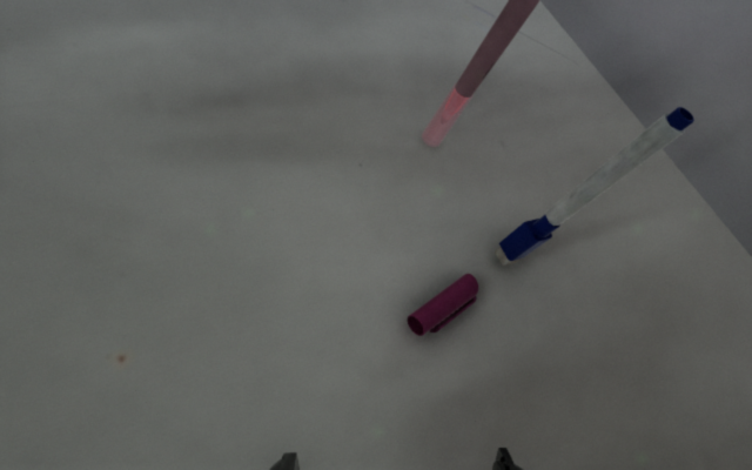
lateral and vertical end effector move to the white pen at (x=630, y=159):
Right by 10cm; up by 3cm.
forward gap from the jaw tips along the approach axis to the pink pen at (x=510, y=28):
16cm.
end effector line-up move for the pink pen at (x=510, y=28):
Right by 6cm; up by 7cm.
left-right and up-down from the tool axis to the clear pink pen cap at (x=455, y=108):
Right by 4cm; up by 3cm.
the blue pen cap at (x=536, y=237) lateral position vs fingertips:
Right by 8cm.
